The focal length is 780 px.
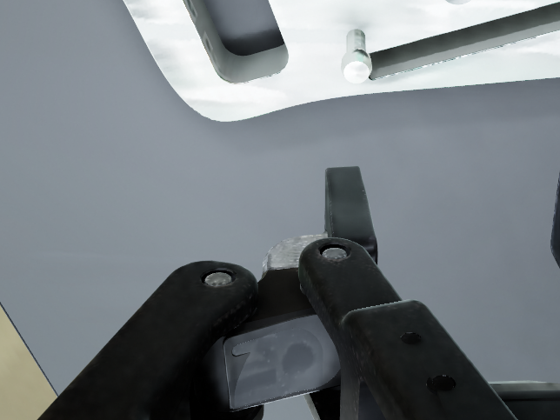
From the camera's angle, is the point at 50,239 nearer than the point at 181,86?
No

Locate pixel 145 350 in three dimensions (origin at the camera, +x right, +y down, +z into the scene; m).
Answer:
(-0.017, 0.018, 0.102)

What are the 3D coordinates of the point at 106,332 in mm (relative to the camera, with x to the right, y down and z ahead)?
(-93, 65, 418)

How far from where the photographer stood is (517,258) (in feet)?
1.20

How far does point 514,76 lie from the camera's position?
278mm

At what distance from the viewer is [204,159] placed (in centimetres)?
33.9

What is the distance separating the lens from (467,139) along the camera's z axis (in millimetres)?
322

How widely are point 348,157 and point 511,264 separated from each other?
3.96 inches

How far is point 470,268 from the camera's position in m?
0.37

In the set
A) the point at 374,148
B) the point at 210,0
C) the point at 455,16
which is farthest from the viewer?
the point at 374,148

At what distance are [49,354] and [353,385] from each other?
0.36m

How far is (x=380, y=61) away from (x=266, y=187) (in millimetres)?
85

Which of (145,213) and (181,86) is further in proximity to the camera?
(145,213)

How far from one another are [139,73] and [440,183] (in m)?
0.14

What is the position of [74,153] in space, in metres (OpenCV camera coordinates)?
(-0.090, -0.025, 0.341)

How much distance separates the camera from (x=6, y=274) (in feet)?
1.29

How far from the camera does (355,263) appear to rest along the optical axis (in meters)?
0.12

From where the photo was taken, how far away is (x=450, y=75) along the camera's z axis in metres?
0.28

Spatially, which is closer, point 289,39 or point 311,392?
point 311,392

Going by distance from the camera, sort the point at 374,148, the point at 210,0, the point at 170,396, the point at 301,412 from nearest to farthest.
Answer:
the point at 170,396 < the point at 210,0 < the point at 374,148 < the point at 301,412

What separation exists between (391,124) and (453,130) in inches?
1.02

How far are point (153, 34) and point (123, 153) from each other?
0.08 metres

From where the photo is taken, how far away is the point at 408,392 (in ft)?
0.28
